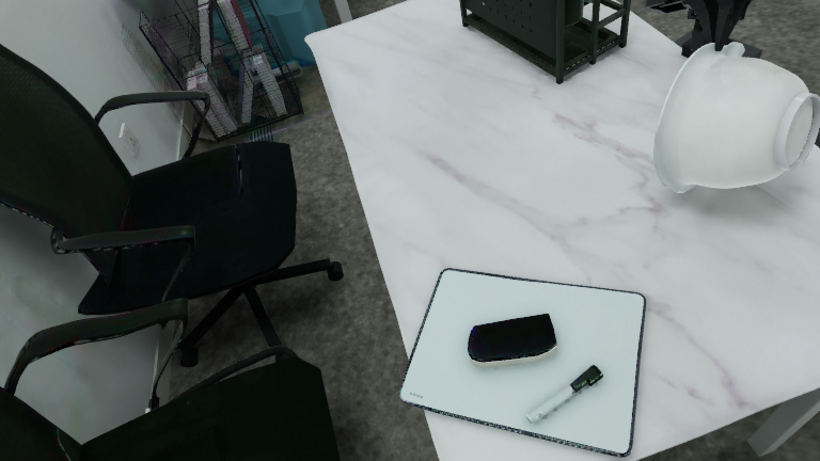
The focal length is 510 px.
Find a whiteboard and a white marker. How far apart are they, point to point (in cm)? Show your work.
Whiteboard: at (504, 406), depth ≈ 65.2 cm
White marker: at (540, 412), depth ≈ 62.6 cm
Difference in the image plane ≈ 4.0 cm
Depth difference = 65.2 − 62.6 = 2.6 cm
Straight-line distance = √(difference in the image plane² + depth difference²) = √(4.0² + 2.6²) = 4.8 cm
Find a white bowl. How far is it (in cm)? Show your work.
Location: (740, 102)
Edges: (667, 94), (796, 168)
Span in pixels = √((796 − 667)² + (168 − 94)²) = 149 px
Real span ≈ 18.5 cm
Depth = focal length × real span / span in pixels = 510 × 18.5 / 149 = 63.3 cm
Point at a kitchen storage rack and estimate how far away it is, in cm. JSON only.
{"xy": [525, 22], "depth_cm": 103.9}
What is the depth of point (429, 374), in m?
0.700
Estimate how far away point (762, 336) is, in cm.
64.6
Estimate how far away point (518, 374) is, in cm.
67.5
